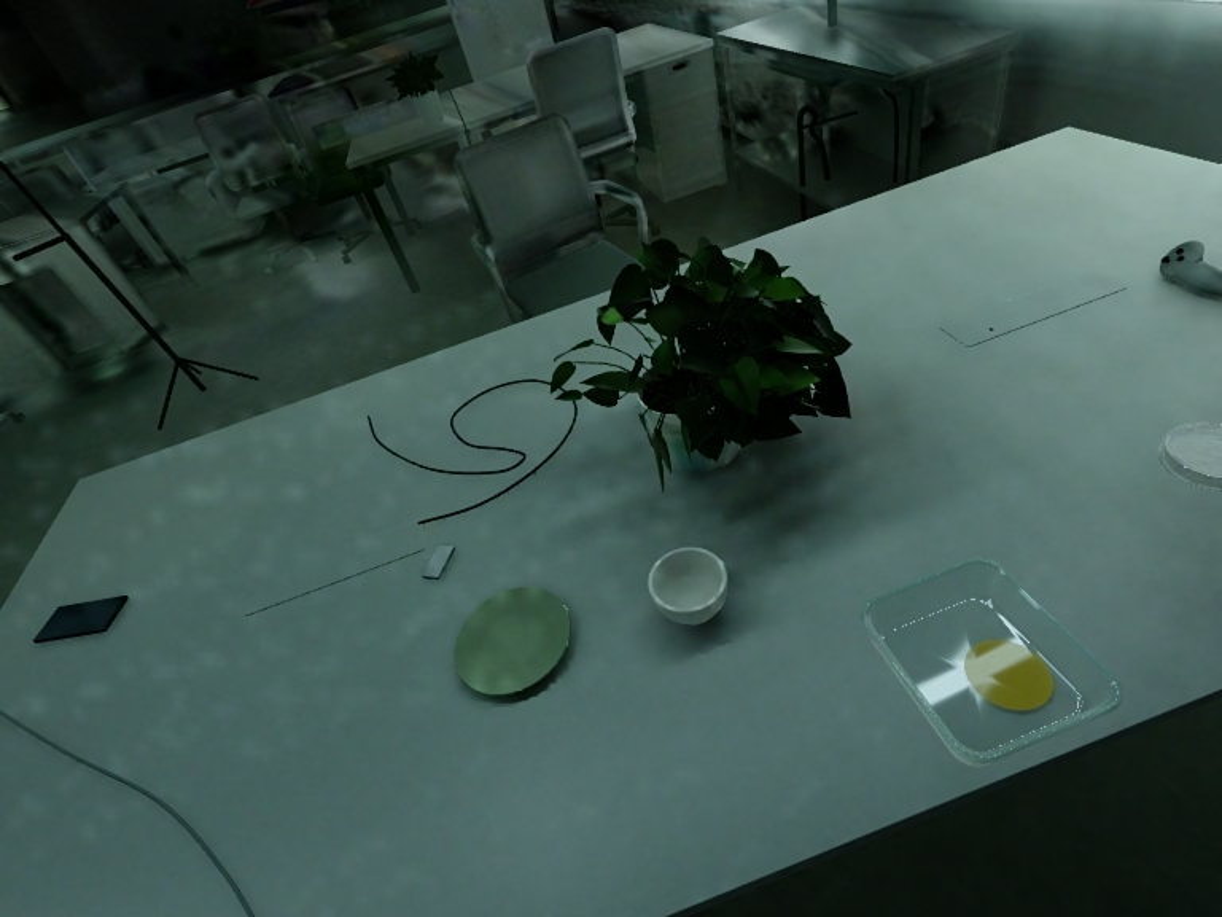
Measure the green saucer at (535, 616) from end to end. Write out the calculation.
Actual span ≈ 15.8 cm
Edges: (459, 676), (564, 606)
Span in pixels = √((564 - 459)² + (676 - 606)²) = 126 px
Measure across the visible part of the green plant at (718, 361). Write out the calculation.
Actual span ≈ 28.8 cm
Edges: (649, 442), (792, 277)
Span in pixels = √((792 - 649)² + (442 - 277)²) = 218 px
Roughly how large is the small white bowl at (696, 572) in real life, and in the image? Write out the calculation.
Actual span ≈ 9.6 cm
Edges: (647, 586), (727, 586)
Span in pixels = 727 - 647 = 80 px
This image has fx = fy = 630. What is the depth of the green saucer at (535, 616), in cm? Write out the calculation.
Distance = focal length · actual span / span in pixels = 630 · 15.8 / 126 = 79.0 cm
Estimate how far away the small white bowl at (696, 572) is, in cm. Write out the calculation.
Distance = focal length · actual span / span in pixels = 630 · 9.6 / 80 = 75.6 cm
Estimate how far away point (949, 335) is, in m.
1.09
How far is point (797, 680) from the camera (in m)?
0.71
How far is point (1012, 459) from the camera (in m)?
0.87
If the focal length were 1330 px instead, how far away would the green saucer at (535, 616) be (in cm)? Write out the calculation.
Distance = focal length · actual span / span in pixels = 1330 · 15.8 / 126 = 166.8 cm
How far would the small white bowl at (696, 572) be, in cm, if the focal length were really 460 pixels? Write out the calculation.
Distance = focal length · actual span / span in pixels = 460 · 9.6 / 80 = 55.2 cm
